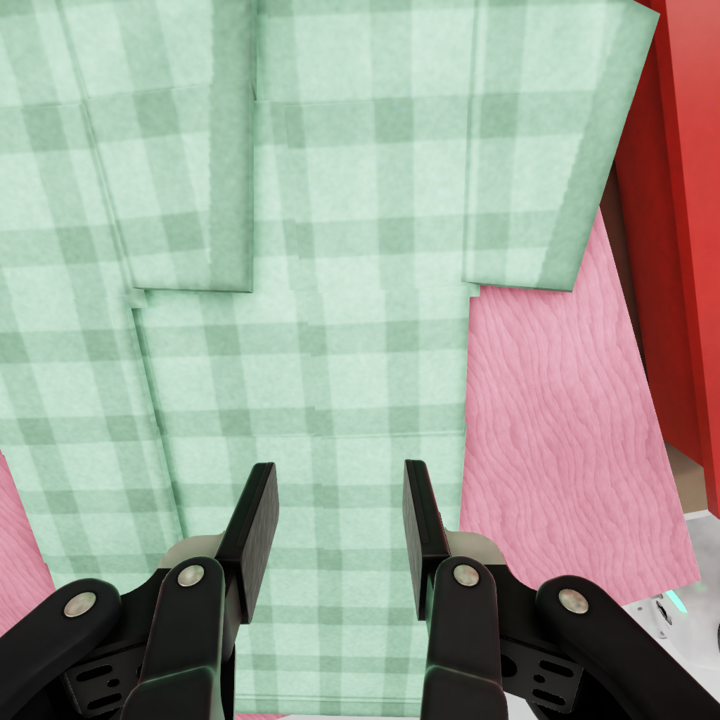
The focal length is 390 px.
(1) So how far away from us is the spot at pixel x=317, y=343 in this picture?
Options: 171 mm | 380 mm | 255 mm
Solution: 171 mm
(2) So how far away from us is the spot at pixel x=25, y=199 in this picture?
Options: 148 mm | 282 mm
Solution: 148 mm
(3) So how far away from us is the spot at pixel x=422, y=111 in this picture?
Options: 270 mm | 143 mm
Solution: 143 mm
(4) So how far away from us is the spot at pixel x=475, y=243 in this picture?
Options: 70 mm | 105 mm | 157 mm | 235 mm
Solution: 157 mm
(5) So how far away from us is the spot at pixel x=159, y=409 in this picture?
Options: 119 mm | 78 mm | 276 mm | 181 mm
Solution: 181 mm
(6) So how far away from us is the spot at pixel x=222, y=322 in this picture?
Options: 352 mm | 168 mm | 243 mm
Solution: 168 mm
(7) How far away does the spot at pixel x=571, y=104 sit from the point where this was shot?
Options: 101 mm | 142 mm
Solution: 142 mm
